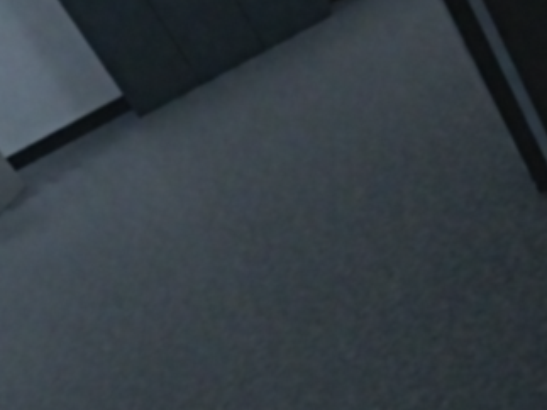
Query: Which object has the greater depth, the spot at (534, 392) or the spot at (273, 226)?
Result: the spot at (273, 226)
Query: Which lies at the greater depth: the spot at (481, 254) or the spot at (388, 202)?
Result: the spot at (388, 202)
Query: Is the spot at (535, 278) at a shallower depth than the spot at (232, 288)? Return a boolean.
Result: true
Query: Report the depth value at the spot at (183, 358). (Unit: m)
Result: roughly 1.57 metres
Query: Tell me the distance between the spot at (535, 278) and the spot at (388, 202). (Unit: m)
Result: roughly 0.56 metres
